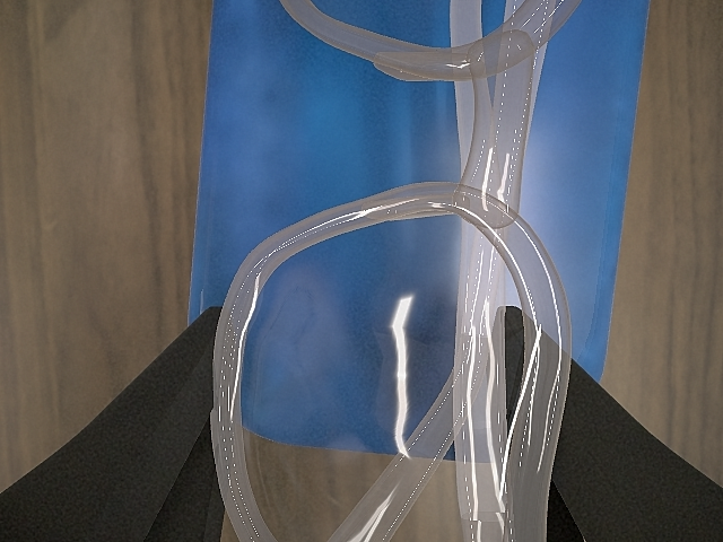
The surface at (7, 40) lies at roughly 18.5 centimetres from the camera.
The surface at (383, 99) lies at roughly 10.9 centimetres from the camera.
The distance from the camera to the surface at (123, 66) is 18.5 centimetres.
